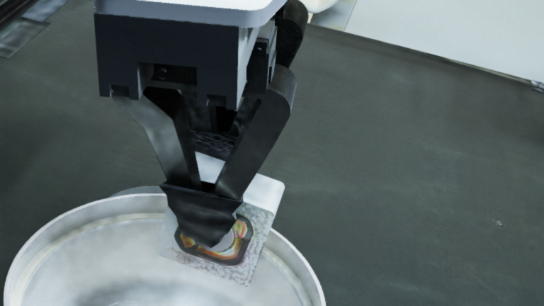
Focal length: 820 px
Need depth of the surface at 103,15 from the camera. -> 191 mm
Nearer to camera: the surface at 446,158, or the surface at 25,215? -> The surface at 25,215
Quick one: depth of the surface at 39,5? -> 610 mm
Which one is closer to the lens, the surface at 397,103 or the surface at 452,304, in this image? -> The surface at 452,304
